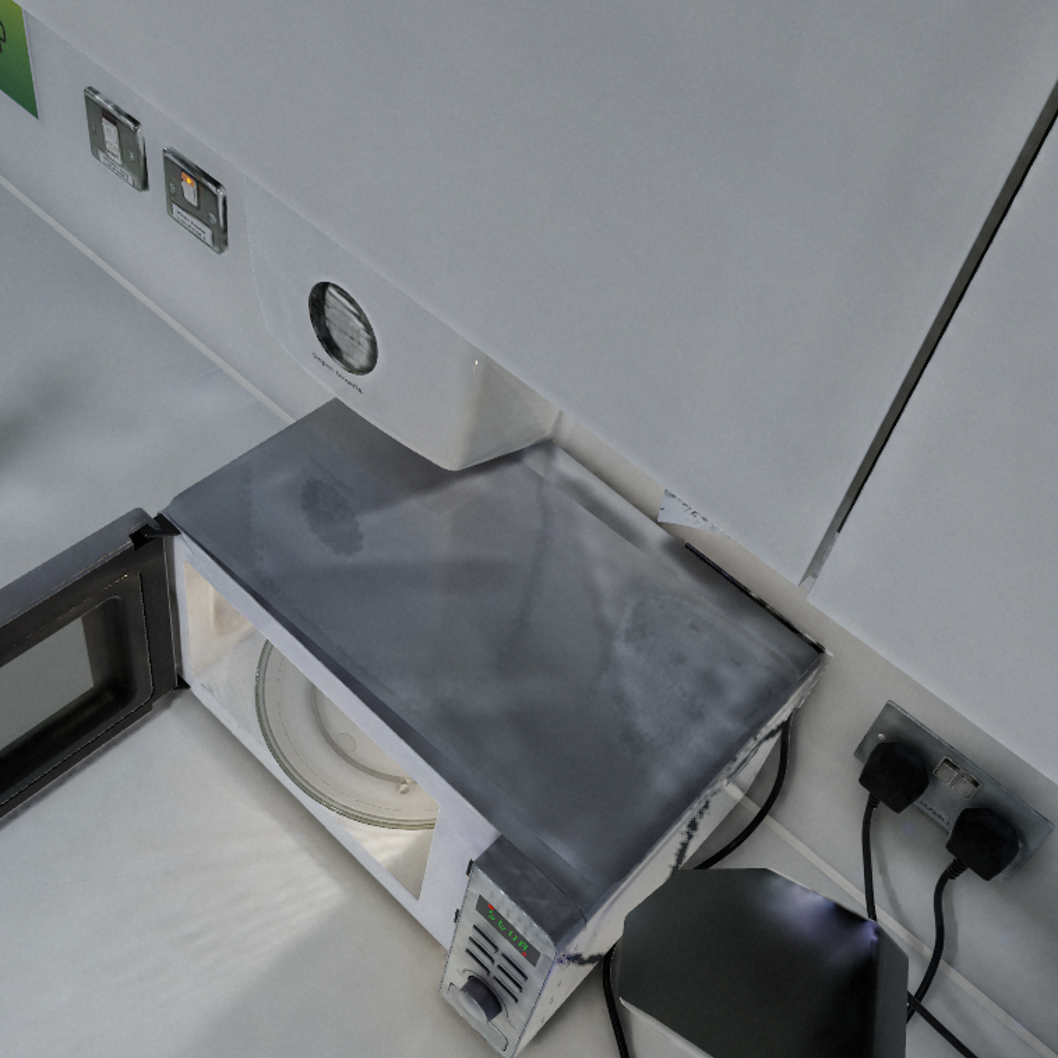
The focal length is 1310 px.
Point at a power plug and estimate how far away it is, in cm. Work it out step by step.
Location: (895, 778)
Edges: (867, 760), (918, 799)
Span in the image = sqrt((918 - 867)^2 + (799 - 760)^2) = 64 px
Physical span ≈ 4.6 cm
Distance from the camera = focal length * physical span / span in the image = 1310 * 4.6 / 64 = 94.2 cm
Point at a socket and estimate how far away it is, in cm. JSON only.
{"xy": [891, 726], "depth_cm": 99.6}
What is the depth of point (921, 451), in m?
0.460
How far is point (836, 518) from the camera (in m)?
0.518
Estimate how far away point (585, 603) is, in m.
0.984
